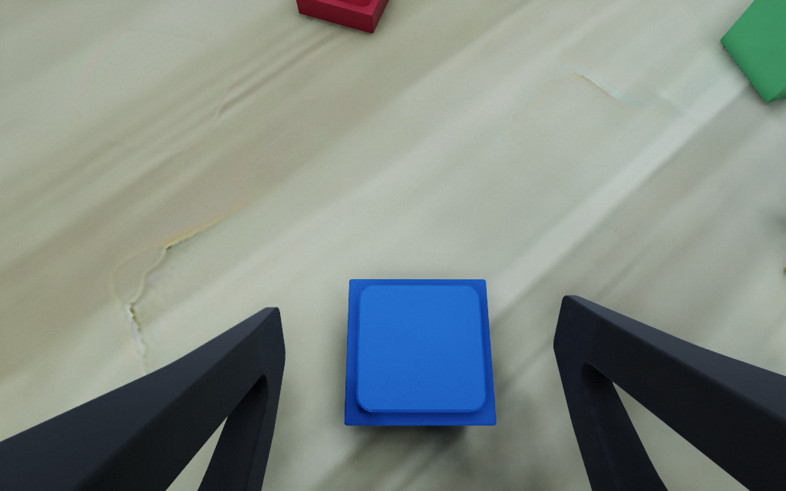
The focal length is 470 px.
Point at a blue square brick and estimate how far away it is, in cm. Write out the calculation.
Position in the image: (435, 324)
Endpoints: (420, 279), (420, 425)
Size in the image = 425 - 279 = 146 px
Real size ≈ 3.2 cm
Distance = focal length * real size / size in the image = 470 * 3.2 / 146 = 10.3 cm
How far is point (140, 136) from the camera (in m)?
0.166
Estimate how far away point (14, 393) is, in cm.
13.5
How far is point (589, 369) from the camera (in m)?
0.088
